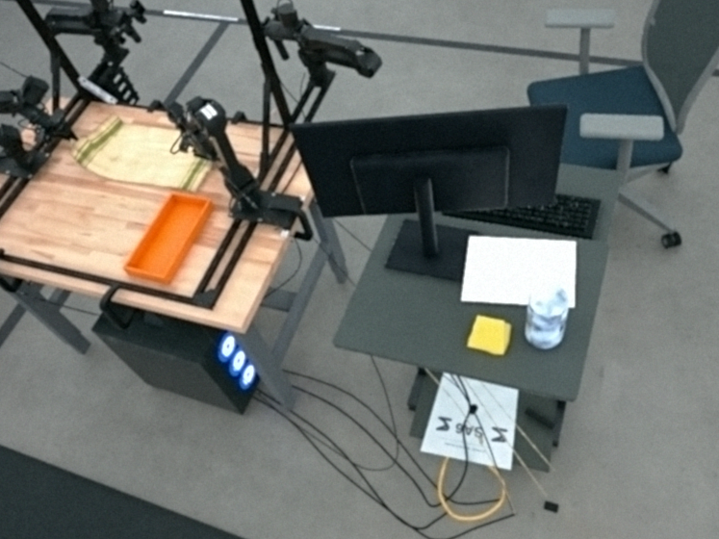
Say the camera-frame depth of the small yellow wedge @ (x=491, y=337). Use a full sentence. The small yellow wedge @ (x=491, y=337) lies at roughly 1.60 metres from the camera.
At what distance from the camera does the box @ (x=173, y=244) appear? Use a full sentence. Relative to the camera, the box @ (x=173, y=244) sits at a depth of 2.18 metres.
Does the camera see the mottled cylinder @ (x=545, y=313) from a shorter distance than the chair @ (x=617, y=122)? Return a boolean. True
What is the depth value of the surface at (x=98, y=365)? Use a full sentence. The picture puts the surface at (x=98, y=365) at a depth of 2.98 metres.
